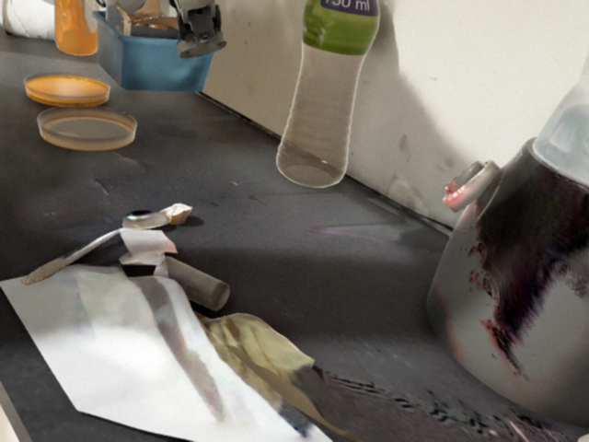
| distant one of the white paper strip located at (141,244), the white paper sheet located at (155,370) | white paper strip |
| the clear round dish located at (111,134) to the surface at (172,63) straight line (metres) | 0.117 |
| nearer of the blue plastic basket located at (151,67) and the clear bottle located at (328,56) | clear bottle |
| farther of the surface at (560,421) and the surface at (100,53) | surface at (100,53) |
